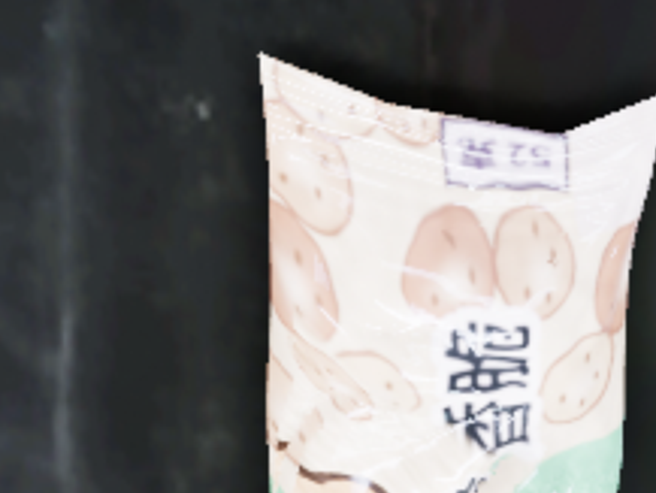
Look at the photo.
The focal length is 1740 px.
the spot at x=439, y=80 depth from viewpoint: 16.6 inches
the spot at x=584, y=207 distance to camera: 16.0 inches
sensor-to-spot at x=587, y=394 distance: 16.0 inches
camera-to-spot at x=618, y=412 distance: 16.4 inches
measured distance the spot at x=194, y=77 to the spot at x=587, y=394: 4.7 inches
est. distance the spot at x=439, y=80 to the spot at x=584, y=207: 1.9 inches
